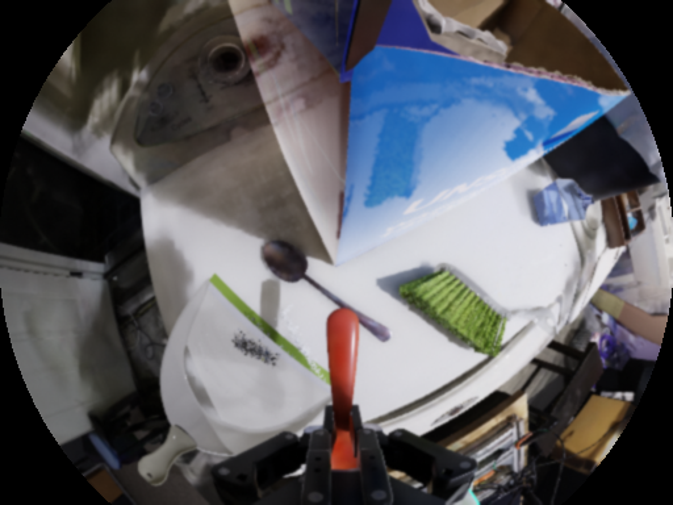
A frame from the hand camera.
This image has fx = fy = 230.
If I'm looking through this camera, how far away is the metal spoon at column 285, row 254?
roughly 10.2 inches
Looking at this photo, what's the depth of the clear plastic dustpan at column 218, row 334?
roughly 9.6 inches
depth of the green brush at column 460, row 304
roughly 8.7 inches
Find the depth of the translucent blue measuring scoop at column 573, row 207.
roughly 9.3 inches
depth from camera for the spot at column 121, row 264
roughly 39.6 inches
